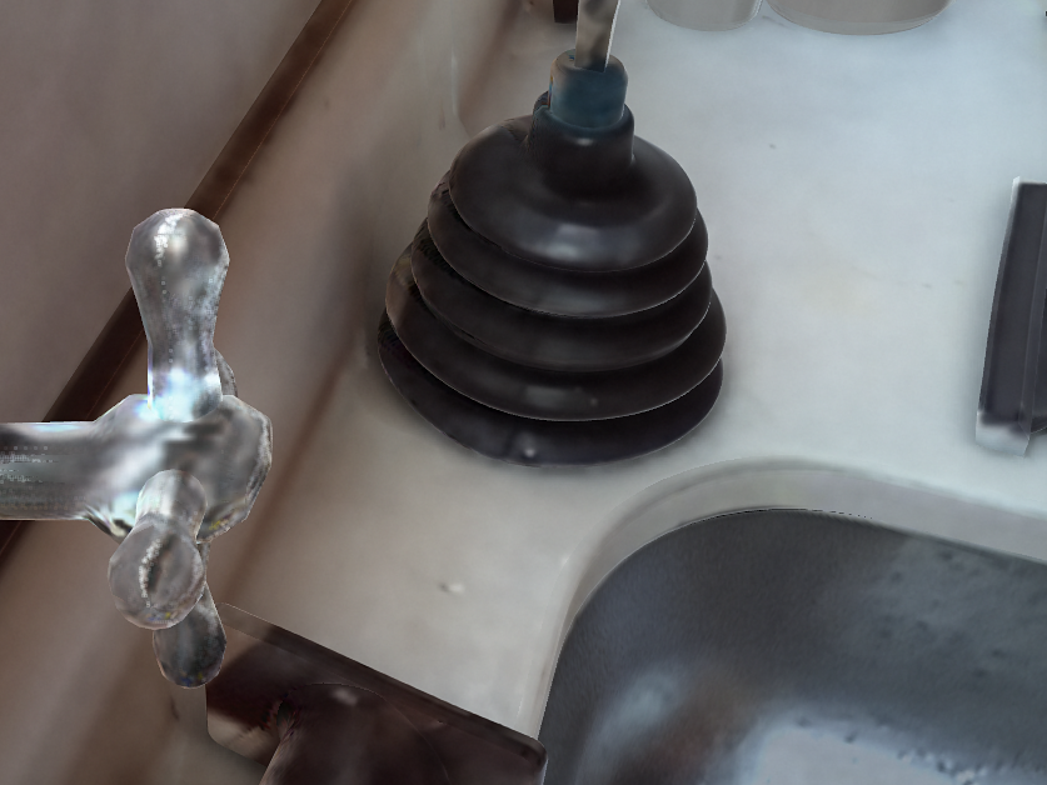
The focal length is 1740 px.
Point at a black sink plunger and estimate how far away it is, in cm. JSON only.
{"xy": [564, 244], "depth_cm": 47.9}
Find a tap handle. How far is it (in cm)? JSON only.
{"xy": [185, 489], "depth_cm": 19.2}
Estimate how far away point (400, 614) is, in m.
0.457
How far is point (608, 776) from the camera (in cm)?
54.7
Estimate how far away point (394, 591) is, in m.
0.463
